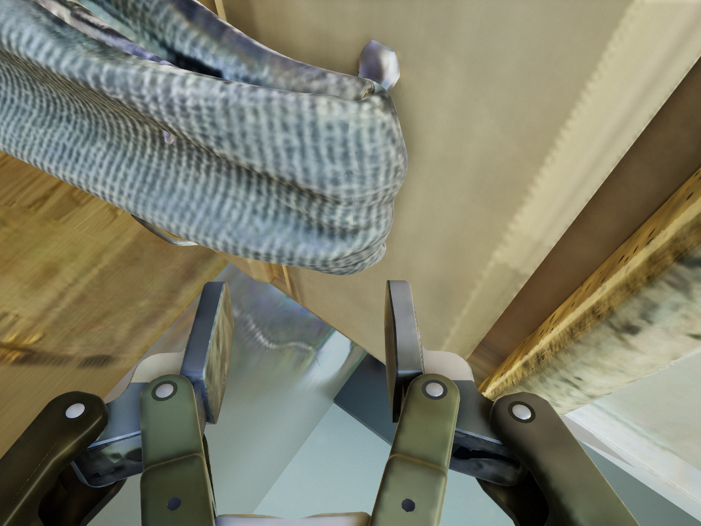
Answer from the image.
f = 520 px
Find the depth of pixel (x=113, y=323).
1.52 metres
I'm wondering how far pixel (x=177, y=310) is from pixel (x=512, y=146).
1.79 metres
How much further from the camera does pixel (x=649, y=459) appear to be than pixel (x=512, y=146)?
1.48 metres
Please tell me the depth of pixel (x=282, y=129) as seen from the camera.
0.15 metres
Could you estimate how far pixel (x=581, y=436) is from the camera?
1.75 metres
